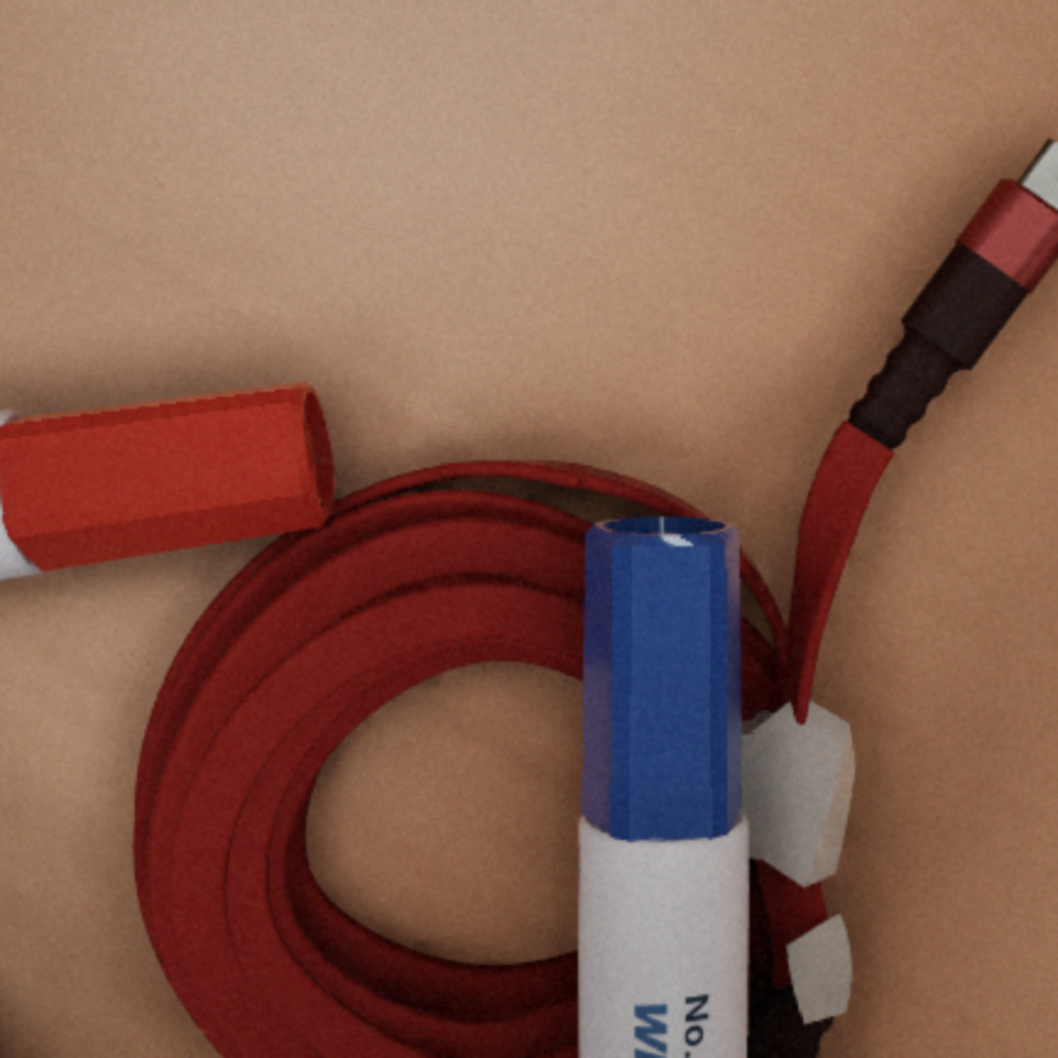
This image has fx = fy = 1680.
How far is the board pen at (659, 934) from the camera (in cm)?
17.9
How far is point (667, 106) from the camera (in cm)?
18.4
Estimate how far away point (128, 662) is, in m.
0.20
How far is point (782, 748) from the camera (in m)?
0.18
